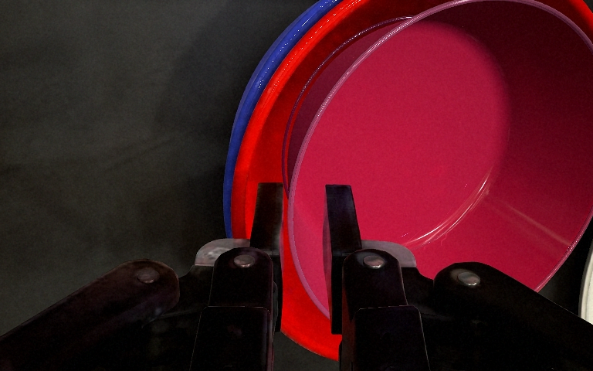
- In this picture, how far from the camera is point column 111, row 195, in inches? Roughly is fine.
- 9 inches
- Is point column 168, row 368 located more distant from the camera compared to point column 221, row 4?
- no
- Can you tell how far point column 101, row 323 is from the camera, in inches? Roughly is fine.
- 5 inches
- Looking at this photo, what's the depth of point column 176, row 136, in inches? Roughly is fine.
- 9 inches
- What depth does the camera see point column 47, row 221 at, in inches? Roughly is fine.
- 9 inches
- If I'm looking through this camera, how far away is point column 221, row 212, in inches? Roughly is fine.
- 10 inches
